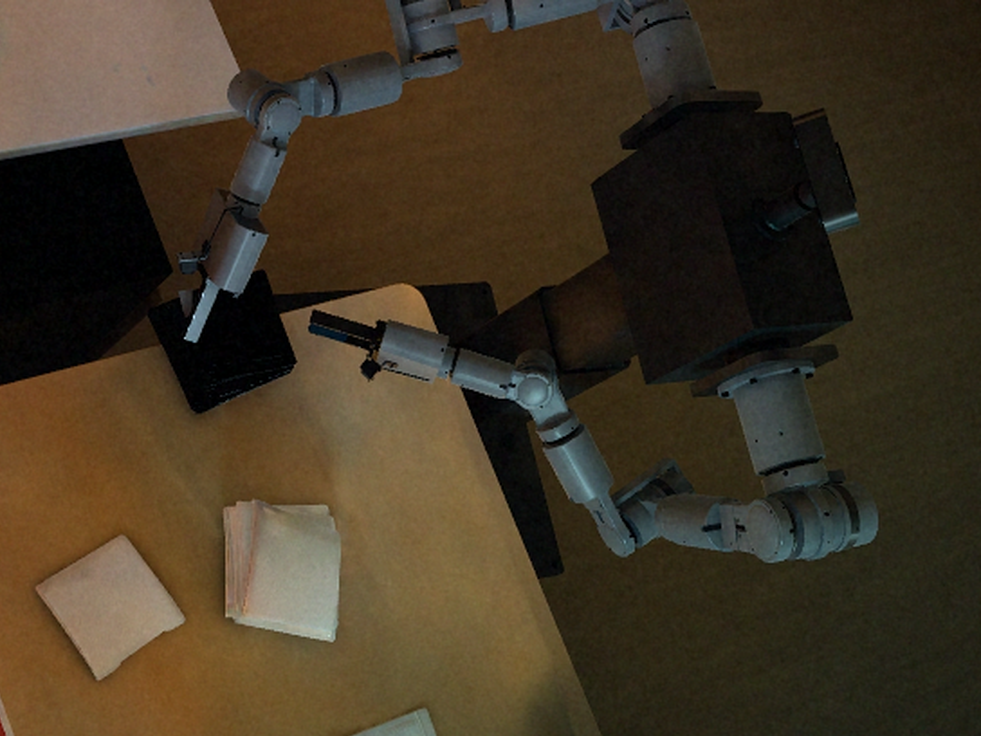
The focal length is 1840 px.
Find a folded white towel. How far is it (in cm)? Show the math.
Position in the image: (116, 614)
Edges: (80, 559), (140, 647)
Span in pixels = sqrt((140 - 80)^2 + (647 - 559)^2) = 107 px
Physical span: about 14.1 cm
Depth = focal length * physical span / span in pixels = 1840 * 14.1 / 107 = 242.5 cm
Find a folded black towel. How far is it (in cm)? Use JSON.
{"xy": [228, 385], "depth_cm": 252.6}
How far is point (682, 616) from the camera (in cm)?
380.7
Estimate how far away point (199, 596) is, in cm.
250.2
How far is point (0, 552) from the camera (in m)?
2.392
